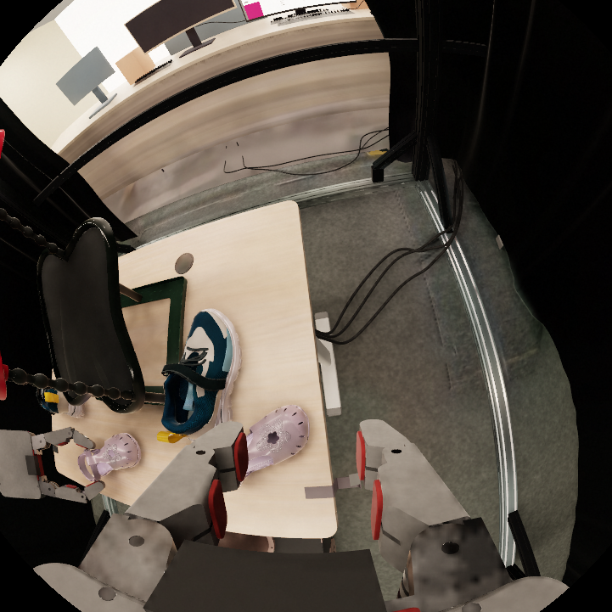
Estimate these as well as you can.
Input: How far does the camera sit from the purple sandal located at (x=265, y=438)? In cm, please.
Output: 32.2 centimetres.
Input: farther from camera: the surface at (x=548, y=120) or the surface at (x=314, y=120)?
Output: The surface at (x=314, y=120).
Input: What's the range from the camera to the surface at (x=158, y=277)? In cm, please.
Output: 51.9 centimetres.
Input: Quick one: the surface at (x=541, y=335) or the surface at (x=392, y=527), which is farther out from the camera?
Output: The surface at (x=541, y=335).
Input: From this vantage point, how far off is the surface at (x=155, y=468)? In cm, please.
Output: 38.4 centimetres.
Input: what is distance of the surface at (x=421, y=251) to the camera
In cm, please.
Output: 104.3 centimetres.
